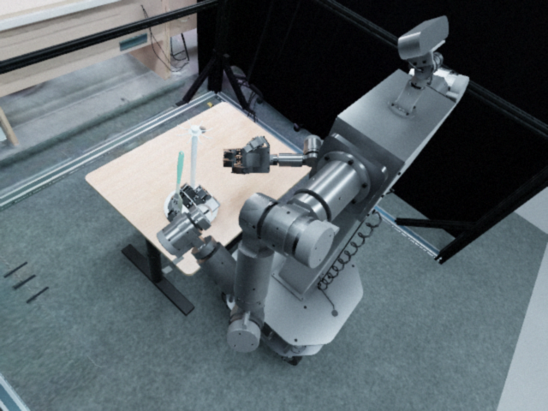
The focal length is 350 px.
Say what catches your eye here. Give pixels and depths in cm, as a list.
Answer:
- green handled spatula [181, 156]: 96.4 cm
- white hook stand [195, 132]: 104.7 cm

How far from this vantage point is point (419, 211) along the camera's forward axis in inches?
97.86

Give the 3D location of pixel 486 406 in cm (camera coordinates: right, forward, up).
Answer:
(109.8, 179.4, -103.6)

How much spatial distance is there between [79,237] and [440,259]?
2150 mm

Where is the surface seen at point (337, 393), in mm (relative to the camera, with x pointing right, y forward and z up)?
(307, 1675, -905)

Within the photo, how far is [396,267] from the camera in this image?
7.130 ft

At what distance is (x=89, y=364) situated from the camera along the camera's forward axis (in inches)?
60.00

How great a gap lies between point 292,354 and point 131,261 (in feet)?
3.110

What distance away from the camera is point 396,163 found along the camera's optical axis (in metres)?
0.715

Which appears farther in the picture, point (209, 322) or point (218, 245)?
point (209, 322)

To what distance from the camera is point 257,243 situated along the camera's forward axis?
0.690 m

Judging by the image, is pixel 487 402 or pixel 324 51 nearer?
pixel 487 402

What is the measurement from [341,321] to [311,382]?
1.461 feet

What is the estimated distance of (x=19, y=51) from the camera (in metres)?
1.781

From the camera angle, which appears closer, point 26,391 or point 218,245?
point 218,245

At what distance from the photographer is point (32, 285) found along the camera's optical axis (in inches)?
65.28

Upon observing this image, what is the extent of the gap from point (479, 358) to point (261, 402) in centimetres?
125.3

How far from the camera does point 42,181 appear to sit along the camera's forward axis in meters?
1.946
